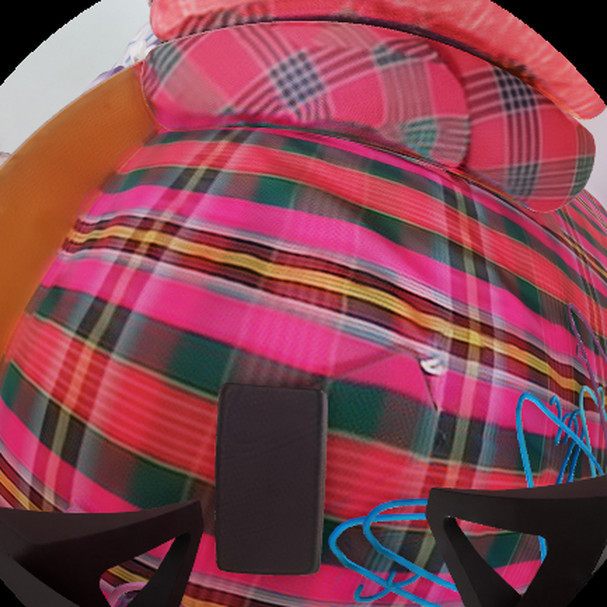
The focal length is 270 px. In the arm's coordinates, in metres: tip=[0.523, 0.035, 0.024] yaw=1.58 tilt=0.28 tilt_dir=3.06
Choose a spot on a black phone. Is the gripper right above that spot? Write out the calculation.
Black phone: at (257, 524)
Spot straight below the gripper: (304, 477)
Error right in the picture ≈ -0.031 m
Error up in the picture ≈ -0.036 m
Picture right, in the arm's axes = (cos(yaw), sin(yaw)) = (cos(1.58), sin(1.58)) = (-0.009, 1.000)
Picture up, in the arm's axes = (-sin(yaw), cos(yaw)) = (-1.000, -0.009)
Move = error right · picture right + error up · picture up = -0.031 · (-0.009, 1.000) + (-0.036) · (-1.000, -0.009) = (0.036, -0.031) m
Target = tip + move = (0.523, 0.035) + (0.036, -0.031) = (0.559, 0.004) m
Distance to move = √(0.036² + (-0.031)²) = 0.048 m
Lined up (within 0.02 m)? 0.048 ≥ 0.02, so no
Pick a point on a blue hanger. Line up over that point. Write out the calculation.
Blue hanger: at (372, 578)
Spot straight below the gripper: (304, 477)
Error right in the picture ≈ 0.052 m
Error up in the picture ≈ -0.091 m
Picture right, in the arm's axes = (cos(yaw), sin(yaw)) = (cos(1.58), sin(1.58)) = (-0.009, 1.000)
Picture up, in the arm's axes = (-sin(yaw), cos(yaw)) = (-1.000, -0.009)
Move = error right · picture right + error up · picture up = 0.052 · (-0.009, 1.000) + (-0.091) · (-1.000, -0.009) = (0.091, 0.053) m
Target = tip + move = (0.523, 0.035) + (0.091, 0.053) = (0.614, 0.088) m
Distance to move = √(0.091² + 0.053²) = 0.105 m
Lined up already (within 0.02 m)? 0.105 ≥ 0.02, so no
